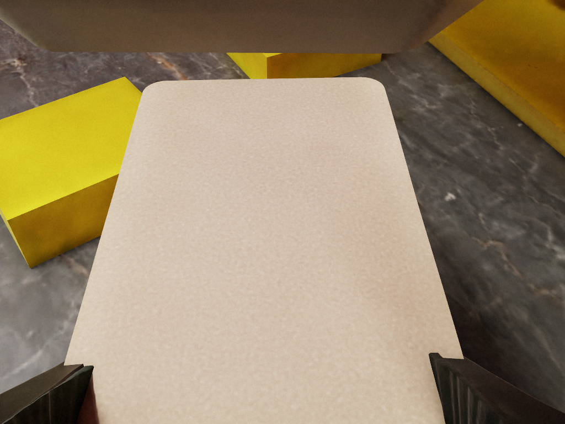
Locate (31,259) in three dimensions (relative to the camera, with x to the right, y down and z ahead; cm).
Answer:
(-10.7, 2.0, 24.3)

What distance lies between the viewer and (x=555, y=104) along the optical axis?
31.5 centimetres

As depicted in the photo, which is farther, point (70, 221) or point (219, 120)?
point (70, 221)

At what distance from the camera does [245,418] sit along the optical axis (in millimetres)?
91

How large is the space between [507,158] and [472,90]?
66mm

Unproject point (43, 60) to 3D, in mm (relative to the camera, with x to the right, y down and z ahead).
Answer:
(-155, -99, 369)

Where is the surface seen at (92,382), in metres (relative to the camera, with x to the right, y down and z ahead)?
(-0.032, 0.029, 0.095)

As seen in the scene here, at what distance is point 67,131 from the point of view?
0.27m

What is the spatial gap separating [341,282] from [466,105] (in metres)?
0.26

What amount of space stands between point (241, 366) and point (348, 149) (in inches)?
2.58

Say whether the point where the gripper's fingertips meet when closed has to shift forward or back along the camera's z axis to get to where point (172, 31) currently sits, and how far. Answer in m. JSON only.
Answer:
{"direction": "back", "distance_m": 0.089}

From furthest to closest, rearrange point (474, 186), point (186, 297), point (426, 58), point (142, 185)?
point (426, 58), point (474, 186), point (142, 185), point (186, 297)

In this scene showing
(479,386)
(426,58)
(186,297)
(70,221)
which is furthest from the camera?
(426,58)

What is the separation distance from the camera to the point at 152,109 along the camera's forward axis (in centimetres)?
15.5

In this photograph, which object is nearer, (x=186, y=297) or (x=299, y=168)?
(x=186, y=297)

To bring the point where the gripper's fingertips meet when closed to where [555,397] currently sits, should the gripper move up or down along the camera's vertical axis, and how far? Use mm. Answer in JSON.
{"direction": "down", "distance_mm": 35}

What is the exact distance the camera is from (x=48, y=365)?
21.2 cm

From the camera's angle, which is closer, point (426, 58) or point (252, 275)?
point (252, 275)

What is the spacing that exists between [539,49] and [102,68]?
0.910 ft

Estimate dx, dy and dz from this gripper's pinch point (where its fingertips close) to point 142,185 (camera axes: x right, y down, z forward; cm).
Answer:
(-3.0, -3.8, 2.0)

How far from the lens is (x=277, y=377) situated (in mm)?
96

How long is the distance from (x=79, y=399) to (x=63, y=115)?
0.694 ft

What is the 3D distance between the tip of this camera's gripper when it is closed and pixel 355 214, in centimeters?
3.9

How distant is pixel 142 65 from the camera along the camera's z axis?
0.36 meters

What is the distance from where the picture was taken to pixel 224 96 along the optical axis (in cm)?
16.0

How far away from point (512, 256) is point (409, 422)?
0.597ft

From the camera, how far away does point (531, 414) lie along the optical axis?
0.07m
